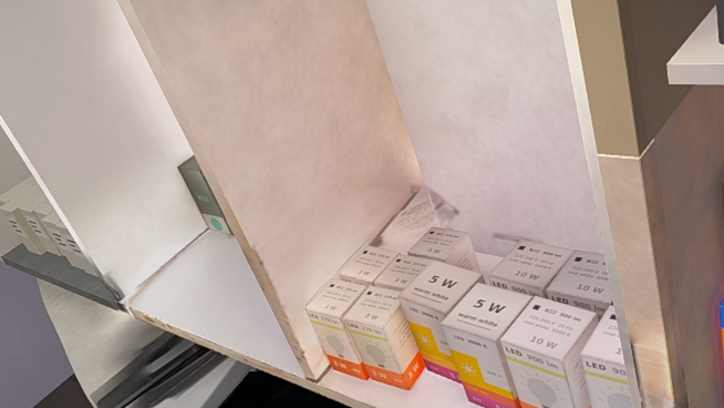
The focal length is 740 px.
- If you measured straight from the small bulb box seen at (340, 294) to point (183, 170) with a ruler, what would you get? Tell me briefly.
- Approximately 0.478 m.
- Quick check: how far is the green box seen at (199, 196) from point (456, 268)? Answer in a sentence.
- They're about 0.573 m apart.
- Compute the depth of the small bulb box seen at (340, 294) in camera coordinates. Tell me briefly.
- Roughly 0.799 m.
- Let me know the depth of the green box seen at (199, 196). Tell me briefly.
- Looks like 1.190 m.
